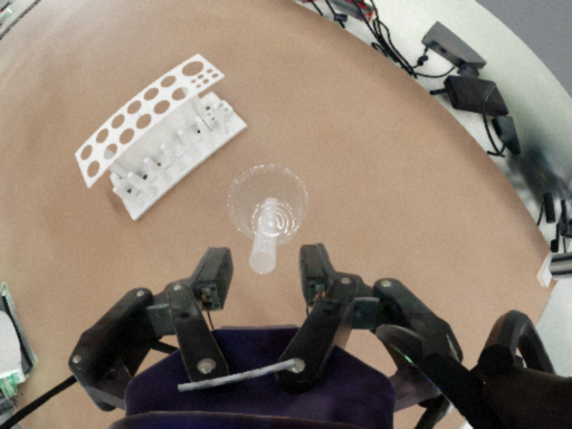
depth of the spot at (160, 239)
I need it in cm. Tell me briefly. Approximately 33.4 centimeters.
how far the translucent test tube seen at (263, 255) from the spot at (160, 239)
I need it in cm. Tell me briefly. Around 21.2 centimeters.
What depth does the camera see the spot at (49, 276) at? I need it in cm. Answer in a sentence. The spot at (49, 276) sits about 31.5 centimeters away.
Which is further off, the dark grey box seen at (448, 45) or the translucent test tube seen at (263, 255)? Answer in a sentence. The dark grey box is further.
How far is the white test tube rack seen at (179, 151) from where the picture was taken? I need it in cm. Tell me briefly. Roughly 36.1 centimeters from the viewpoint.
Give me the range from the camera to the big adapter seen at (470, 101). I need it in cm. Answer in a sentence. The camera is 36.6 centimeters from the big adapter seen at (470, 101).
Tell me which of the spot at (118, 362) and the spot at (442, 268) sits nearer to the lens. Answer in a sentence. The spot at (118, 362) is closer to the camera.
